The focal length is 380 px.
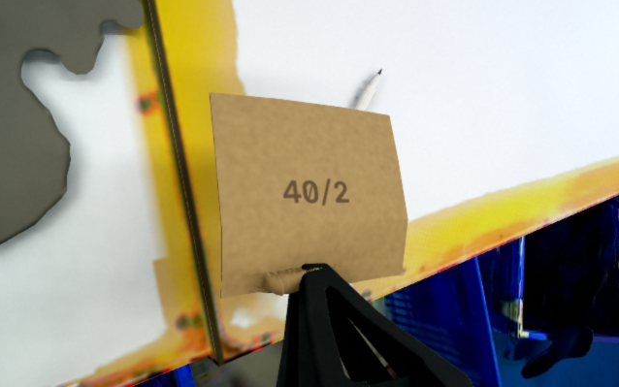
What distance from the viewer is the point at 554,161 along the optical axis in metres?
0.494

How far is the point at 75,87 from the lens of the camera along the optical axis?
8.24 inches

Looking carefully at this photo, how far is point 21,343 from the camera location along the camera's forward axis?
0.615 ft

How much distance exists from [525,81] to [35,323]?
0.530 m

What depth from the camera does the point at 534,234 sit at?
1.387 metres

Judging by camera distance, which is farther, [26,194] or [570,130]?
[570,130]

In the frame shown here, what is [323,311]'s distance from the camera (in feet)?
0.506

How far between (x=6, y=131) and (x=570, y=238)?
1674 mm

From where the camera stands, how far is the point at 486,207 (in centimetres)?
40.5

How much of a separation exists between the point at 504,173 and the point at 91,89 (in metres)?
0.404

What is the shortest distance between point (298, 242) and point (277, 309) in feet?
0.350

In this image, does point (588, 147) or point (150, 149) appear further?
point (588, 147)

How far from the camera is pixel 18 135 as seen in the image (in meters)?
0.182

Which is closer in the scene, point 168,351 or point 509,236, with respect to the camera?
point 168,351

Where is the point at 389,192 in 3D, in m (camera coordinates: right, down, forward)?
(0.044, -0.001, 0.210)

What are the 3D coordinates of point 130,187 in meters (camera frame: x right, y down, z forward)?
(-0.103, -0.003, 0.220)

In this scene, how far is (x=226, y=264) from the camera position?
0.527 ft

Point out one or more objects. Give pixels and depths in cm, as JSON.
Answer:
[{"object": "brown paper slip", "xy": [309, 171], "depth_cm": 18.6}, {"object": "white marker pen", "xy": [363, 105], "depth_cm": 30.8}]
